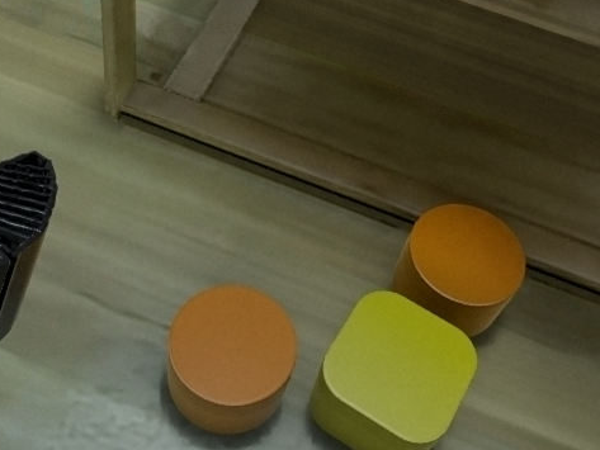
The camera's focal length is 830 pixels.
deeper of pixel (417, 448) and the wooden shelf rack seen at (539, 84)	the wooden shelf rack seen at (539, 84)
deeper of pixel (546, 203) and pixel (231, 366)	pixel (546, 203)
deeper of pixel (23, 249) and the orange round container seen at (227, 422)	the orange round container seen at (227, 422)
